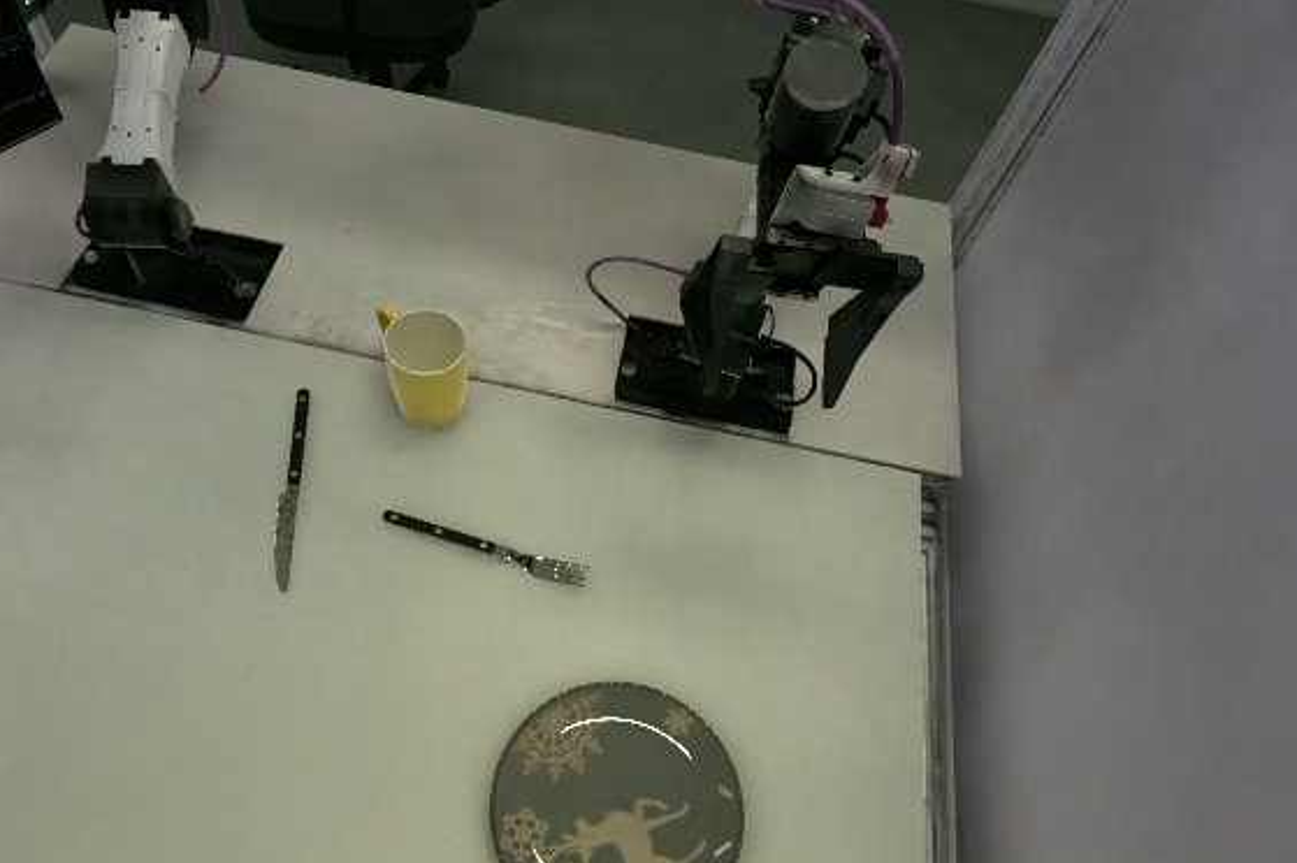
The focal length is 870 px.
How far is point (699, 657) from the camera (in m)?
0.827
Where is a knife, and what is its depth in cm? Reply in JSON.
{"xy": [291, 511], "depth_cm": 85.3}
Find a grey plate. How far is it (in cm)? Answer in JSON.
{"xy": [597, 803], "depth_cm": 74.8}
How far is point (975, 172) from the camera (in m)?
1.100
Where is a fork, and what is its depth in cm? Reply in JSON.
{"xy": [539, 567], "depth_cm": 85.3}
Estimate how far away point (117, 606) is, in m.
0.793
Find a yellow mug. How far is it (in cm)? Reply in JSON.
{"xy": [430, 363], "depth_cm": 93.2}
